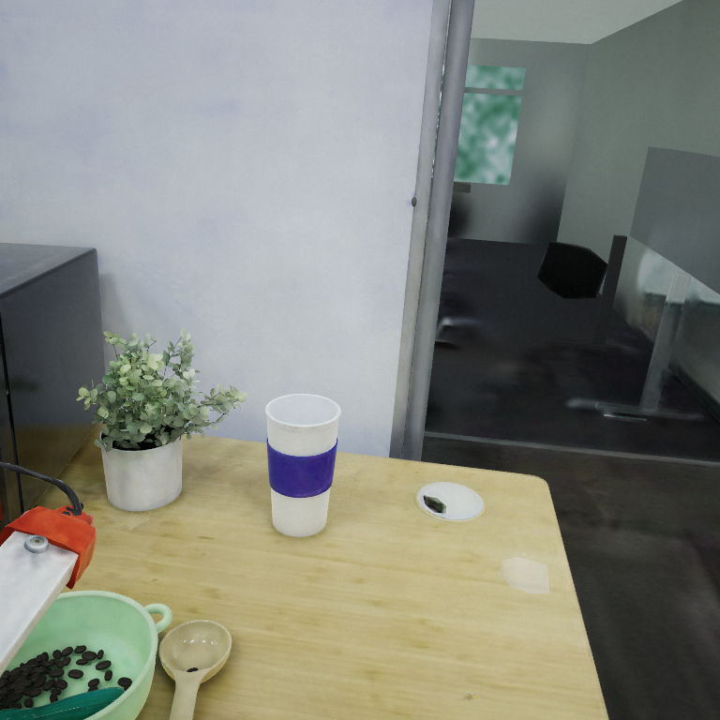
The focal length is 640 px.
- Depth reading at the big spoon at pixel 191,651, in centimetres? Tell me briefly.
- Close to 61.0 centimeters.
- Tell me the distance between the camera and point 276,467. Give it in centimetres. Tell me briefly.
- 74.9 centimeters or so.
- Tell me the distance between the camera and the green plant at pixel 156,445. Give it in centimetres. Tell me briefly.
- Maybe 79.3 centimeters.
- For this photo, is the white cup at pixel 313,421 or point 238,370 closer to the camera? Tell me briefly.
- The white cup at pixel 313,421 is nearer the lens.
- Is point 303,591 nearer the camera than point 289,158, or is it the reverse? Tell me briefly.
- It looks like point 303,591 is nearer.
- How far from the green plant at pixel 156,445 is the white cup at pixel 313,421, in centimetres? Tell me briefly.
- Just about 19.8 centimeters.
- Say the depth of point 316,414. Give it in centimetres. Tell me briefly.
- Around 79.9 centimeters.
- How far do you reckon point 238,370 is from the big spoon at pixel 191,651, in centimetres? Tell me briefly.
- approx 49.1 centimeters
